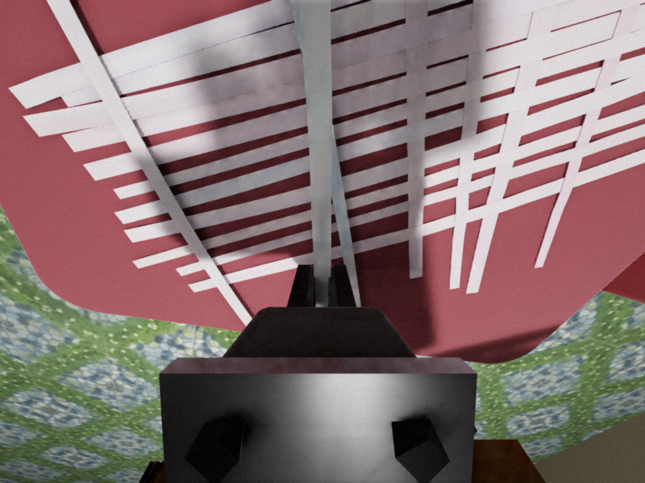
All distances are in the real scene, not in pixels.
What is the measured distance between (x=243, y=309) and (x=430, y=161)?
168 mm

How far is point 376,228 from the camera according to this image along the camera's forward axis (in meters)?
0.13

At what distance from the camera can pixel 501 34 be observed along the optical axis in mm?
84

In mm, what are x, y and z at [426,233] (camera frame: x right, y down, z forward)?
(71, -5, 128)

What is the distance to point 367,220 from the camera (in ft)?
0.40

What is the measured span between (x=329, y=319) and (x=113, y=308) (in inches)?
8.59

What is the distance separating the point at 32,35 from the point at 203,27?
0.252 ft

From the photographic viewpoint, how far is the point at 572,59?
0.293ft

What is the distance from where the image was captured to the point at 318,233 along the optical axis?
0.269 ft

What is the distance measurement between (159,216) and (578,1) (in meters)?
0.24

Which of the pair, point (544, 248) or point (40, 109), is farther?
point (544, 248)

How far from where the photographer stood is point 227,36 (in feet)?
0.27

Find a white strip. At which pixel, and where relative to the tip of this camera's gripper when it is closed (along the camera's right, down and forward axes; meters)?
(69, 14), offset (-0.104, -0.120, -0.031)

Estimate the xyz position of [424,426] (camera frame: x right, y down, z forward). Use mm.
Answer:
(8, 15, 15)

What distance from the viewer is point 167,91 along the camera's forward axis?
9.0 centimetres

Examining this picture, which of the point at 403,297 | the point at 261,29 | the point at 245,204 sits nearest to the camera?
the point at 261,29

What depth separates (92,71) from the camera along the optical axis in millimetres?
85

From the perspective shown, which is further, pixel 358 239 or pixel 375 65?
pixel 358 239
